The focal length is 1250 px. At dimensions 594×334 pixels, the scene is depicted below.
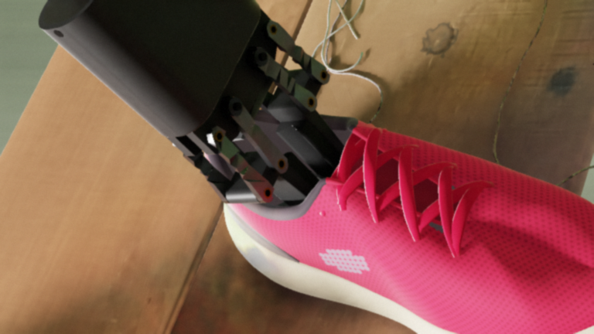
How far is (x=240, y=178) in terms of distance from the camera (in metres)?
0.702

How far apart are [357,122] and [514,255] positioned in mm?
118

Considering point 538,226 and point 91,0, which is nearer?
point 91,0

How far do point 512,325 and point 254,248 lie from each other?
19.3 centimetres

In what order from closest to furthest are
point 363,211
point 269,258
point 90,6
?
point 90,6, point 363,211, point 269,258

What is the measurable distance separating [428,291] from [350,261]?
0.056 meters

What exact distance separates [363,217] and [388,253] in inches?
0.95

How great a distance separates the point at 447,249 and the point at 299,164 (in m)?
0.102

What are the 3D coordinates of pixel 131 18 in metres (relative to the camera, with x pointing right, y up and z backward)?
(-0.082, 0.073, -0.616)

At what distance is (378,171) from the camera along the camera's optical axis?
69.6 centimetres

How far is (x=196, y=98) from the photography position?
0.647 m

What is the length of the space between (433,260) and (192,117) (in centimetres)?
15.1

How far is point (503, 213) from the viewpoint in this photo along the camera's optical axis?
674 mm

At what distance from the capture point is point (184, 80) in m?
0.641

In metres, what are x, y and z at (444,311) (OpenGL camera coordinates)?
(0.081, -0.080, -0.685)

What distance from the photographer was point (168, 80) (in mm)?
634

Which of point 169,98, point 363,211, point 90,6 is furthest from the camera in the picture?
point 363,211

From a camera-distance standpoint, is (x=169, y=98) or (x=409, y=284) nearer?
(x=169, y=98)

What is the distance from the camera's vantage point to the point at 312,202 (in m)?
0.697

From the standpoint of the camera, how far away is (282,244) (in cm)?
75.4

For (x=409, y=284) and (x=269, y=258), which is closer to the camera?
(x=409, y=284)

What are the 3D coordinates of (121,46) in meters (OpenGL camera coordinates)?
(-0.087, 0.059, -0.615)

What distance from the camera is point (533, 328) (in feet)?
2.154
